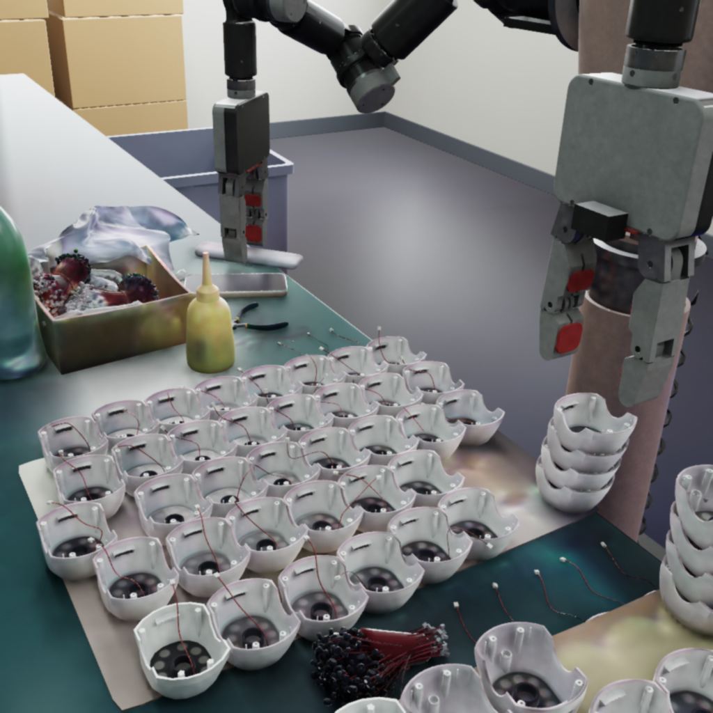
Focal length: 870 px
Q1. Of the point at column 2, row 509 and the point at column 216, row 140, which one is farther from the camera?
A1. the point at column 216, row 140

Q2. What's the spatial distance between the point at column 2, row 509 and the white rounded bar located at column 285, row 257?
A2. 2.4 ft

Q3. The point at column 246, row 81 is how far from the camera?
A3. 4.6 ft

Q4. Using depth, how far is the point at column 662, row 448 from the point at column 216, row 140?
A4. 3.0 ft

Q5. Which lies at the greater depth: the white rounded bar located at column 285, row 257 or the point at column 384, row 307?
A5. the point at column 384, row 307

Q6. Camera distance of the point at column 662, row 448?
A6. 4.9 ft

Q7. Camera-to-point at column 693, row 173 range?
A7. 2.2 ft

